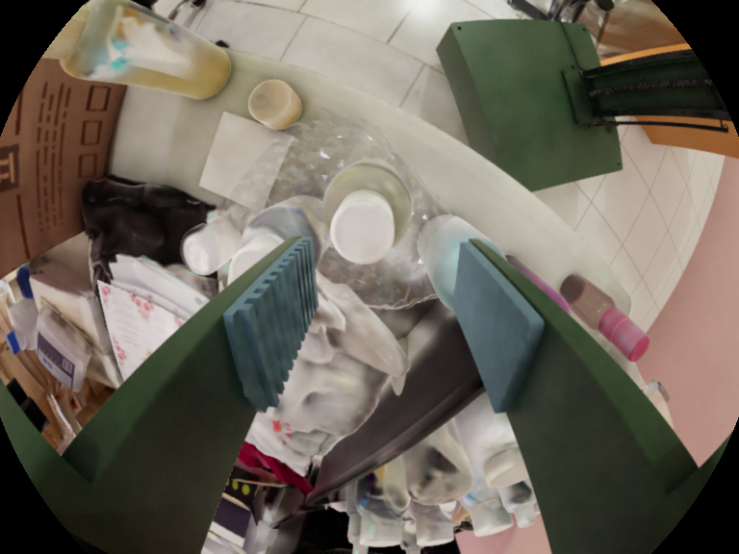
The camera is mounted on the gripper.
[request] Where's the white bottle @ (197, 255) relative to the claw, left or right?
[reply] I'm going with left.
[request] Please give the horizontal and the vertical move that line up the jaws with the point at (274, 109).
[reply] Move the gripper 8.6 centimetres left and 8.4 centimetres up.
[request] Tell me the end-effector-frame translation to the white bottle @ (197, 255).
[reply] The hand-frame displacement from the fingertips to the white bottle @ (197, 255) is 16.5 centimetres left, 3.3 centimetres down and 11.6 centimetres forward.
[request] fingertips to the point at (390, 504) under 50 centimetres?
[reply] Yes
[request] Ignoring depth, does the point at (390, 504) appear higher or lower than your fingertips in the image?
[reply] The point at (390, 504) is lower in the image.
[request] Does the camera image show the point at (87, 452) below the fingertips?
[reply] Yes.
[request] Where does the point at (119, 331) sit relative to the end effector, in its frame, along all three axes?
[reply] 31.9 centimetres left, 12.1 centimetres down and 9.3 centimetres forward.
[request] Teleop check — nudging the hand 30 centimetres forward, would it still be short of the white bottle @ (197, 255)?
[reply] No
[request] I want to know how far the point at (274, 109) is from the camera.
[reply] Estimated at 17.8 centimetres.
